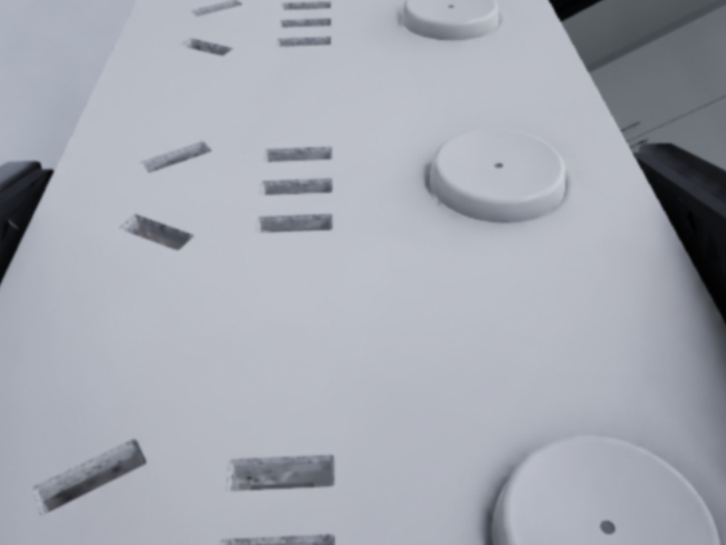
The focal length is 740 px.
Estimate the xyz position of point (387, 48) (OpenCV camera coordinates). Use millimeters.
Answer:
(4, -32, 105)

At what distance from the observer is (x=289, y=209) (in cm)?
7.8

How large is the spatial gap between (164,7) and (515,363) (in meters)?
0.087

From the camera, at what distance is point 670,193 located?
0.079 meters

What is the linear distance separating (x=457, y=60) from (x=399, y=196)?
32 mm

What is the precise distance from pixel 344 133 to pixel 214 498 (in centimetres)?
4.9

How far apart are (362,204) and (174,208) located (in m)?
0.020

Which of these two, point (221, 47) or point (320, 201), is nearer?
point (320, 201)

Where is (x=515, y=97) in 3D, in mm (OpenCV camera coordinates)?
(20, -23, 94)

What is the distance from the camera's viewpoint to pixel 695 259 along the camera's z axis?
0.073 meters

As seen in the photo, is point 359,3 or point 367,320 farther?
point 359,3

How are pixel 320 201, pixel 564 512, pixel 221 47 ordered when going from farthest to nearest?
pixel 221 47
pixel 320 201
pixel 564 512

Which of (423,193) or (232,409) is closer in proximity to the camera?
(232,409)

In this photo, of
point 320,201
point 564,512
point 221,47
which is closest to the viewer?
point 564,512

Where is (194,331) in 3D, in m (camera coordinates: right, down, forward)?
(-0.015, 0.005, 0.066)

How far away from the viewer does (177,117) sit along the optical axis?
3.63 inches

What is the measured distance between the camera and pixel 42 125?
0.244m

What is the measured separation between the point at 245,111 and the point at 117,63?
0.024 meters

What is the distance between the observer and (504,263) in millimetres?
71

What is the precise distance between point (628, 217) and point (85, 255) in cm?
5.5

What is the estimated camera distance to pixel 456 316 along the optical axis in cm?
6.6

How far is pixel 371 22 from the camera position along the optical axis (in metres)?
0.111

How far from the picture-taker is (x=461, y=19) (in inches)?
4.18
